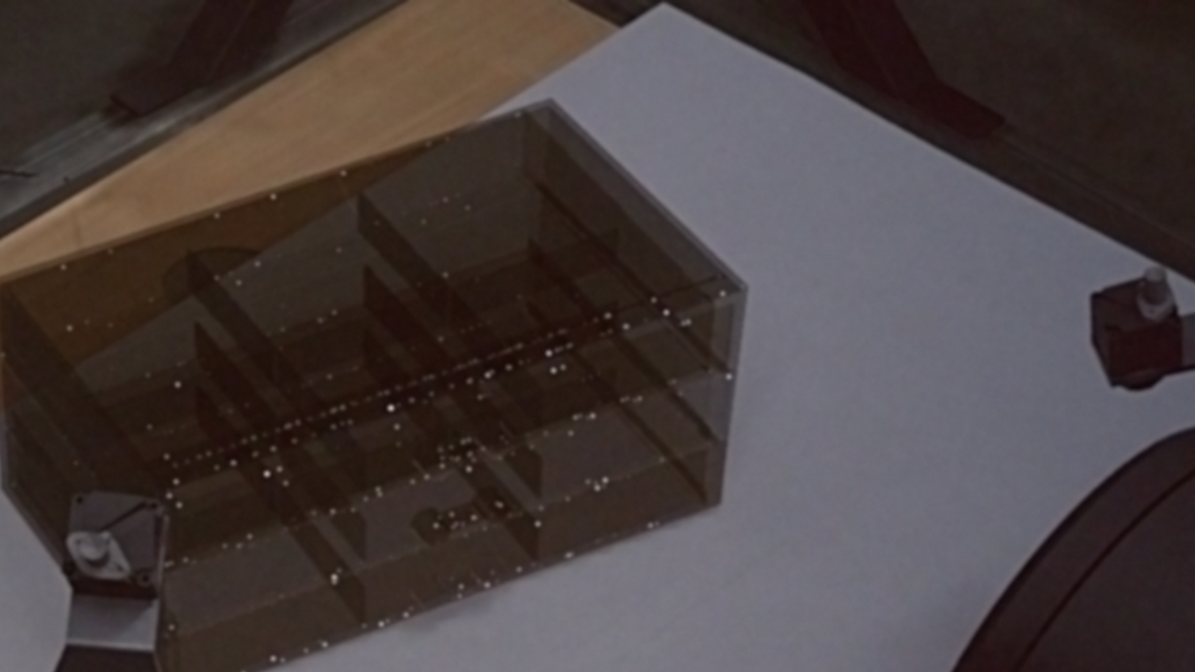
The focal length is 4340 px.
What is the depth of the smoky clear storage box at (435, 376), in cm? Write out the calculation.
Real span ≈ 27.6 cm
Opposite edges: (18, 512), (740, 278)
Span in the image = sqrt((740 - 18)^2 + (512 - 278)^2) = 759 px
Depth = focal length * real span / span in the image = 4340 * 27.6 / 759 = 157.8 cm
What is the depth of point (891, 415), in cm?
165.4
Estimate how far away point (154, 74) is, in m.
2.779
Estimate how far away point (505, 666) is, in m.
1.552
